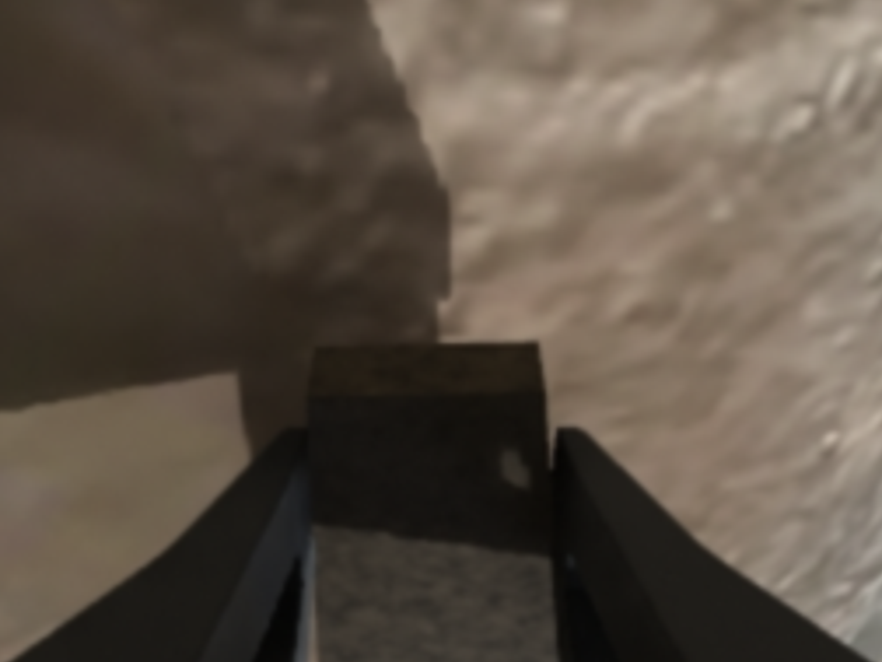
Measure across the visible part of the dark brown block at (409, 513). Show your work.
True size ≈ 2.7 cm
Opposite edges: (312, 518), (552, 508)
Apparent size = √((552 - 312)² + (518 - 508)²) = 240 px
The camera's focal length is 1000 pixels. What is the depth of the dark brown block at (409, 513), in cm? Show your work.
Distance from the camera = focal length × true size / apparent size = 1000 × 2.7 / 240 = 11.2 cm
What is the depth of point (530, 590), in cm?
12.4
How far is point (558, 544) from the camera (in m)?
0.112
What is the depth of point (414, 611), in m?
0.127
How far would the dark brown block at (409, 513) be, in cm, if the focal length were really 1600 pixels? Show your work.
Distance from the camera = focal length × true size / apparent size = 1600 × 2.7 / 240 = 18.0 cm
